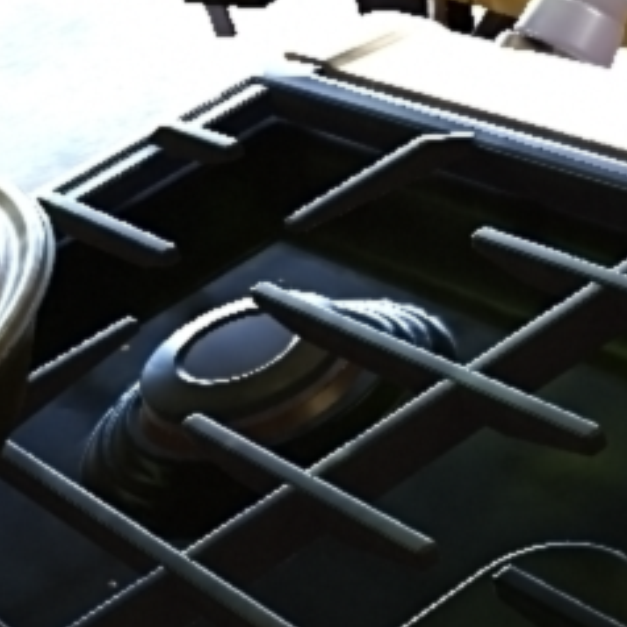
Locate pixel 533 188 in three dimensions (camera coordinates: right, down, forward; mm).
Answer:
(76, -43, 780)

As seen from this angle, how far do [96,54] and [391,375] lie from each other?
446 millimetres

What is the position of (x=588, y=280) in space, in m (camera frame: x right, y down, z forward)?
(0.082, -0.010, 0.670)

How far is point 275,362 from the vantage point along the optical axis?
75.5cm

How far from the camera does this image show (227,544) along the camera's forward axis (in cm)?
61.2

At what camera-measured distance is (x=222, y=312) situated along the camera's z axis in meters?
0.802

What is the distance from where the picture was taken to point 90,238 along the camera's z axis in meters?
0.833

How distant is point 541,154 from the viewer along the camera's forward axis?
0.773 metres

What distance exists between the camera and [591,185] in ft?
2.456

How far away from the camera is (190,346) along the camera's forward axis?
2.580 ft

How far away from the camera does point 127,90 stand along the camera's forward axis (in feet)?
3.358

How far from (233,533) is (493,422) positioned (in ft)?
0.269

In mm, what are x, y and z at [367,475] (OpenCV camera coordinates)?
(15, 46, 632)

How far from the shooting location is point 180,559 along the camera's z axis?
1.989 feet
